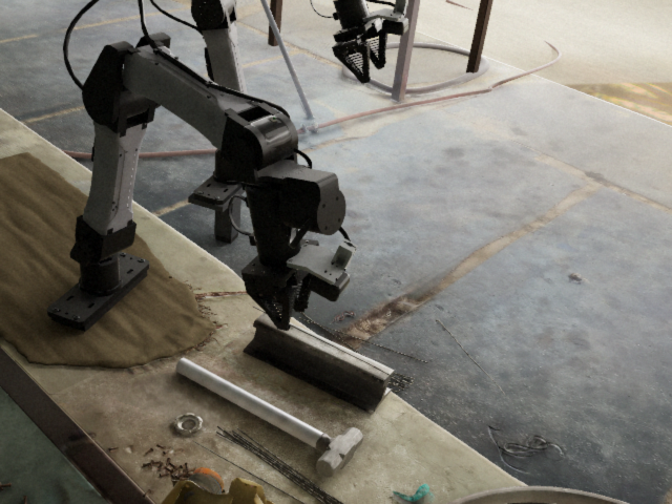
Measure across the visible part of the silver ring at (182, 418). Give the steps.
True size ≈ 3.9 cm
Opposite edges: (174, 423), (202, 423)
Size in the image = 202 - 174 = 28 px
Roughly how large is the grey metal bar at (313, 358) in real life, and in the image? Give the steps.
True size ≈ 24.0 cm
Opposite edges: (255, 330), (387, 394)
Size in the image = sqrt((387 - 255)^2 + (394 - 330)^2) = 147 px
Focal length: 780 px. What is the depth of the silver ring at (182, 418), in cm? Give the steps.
Distance = focal length * true size / size in the image = 780 * 3.9 / 28 = 108.6 cm
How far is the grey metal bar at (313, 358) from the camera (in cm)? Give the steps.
Distance = focal length * true size / size in the image = 780 * 24.0 / 147 = 127.3 cm
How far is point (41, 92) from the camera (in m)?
2.319
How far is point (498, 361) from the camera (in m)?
1.500
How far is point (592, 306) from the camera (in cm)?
169.0
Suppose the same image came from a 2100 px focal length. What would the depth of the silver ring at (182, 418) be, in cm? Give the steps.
Distance = focal length * true size / size in the image = 2100 * 3.9 / 28 = 292.5 cm
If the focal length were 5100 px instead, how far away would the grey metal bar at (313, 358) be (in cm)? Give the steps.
Distance = focal length * true size / size in the image = 5100 * 24.0 / 147 = 832.7 cm
